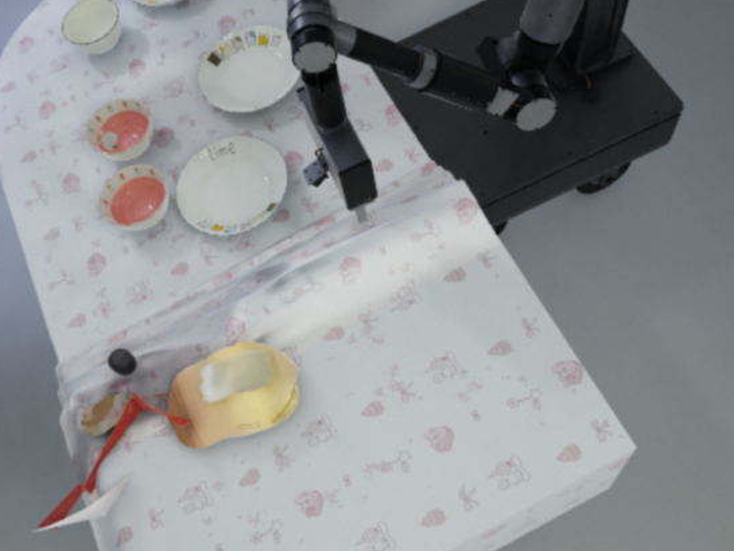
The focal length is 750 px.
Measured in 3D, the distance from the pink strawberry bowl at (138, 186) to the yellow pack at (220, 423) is 53 cm.
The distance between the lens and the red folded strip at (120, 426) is 108 cm.
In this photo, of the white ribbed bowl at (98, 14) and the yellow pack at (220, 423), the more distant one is the white ribbed bowl.
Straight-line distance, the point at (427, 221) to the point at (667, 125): 87 cm.
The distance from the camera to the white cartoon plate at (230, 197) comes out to 134 cm.
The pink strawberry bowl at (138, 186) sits 136 cm from the camera.
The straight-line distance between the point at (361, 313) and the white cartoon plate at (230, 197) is 37 cm.
